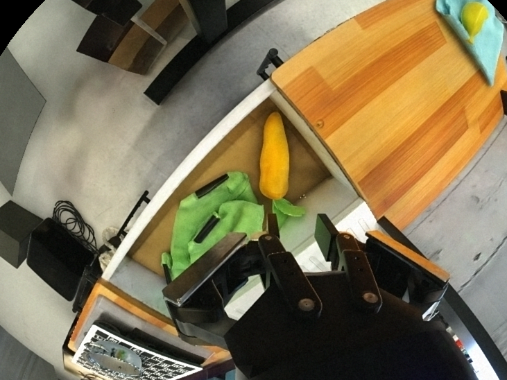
Q1. Does the orange carrot at (269, 182) lie left or right of the jaws?
A1. left

Q2. Does the spot at pixel (348, 155) lie left or right of the jaws?
A2. right

Q3. Does the spot at pixel (434, 150) lie left or right of the jaws?
A3. right

Q4. Does the spot at pixel (376, 51) lie left or right of the jaws?
A4. right

Q5. How much up or down, in gripper terms, separates the jaws' aim from the orange carrot at (269, 182)?
A5. up: 0.8 cm

Q6. Tell me whether the jaws would still fall short of the orange carrot at (269, 182) once pushed 6 cm along their axis. Return a boolean.
A6. true

Q7. My camera shows the spot at pixel (434, 150); should I move up or down in this frame to point straight at it?
A7. up

Q8. The spot at pixel (434, 150): how far in front of the fingers, along the direction the hand points?
A8. around 5.7 cm

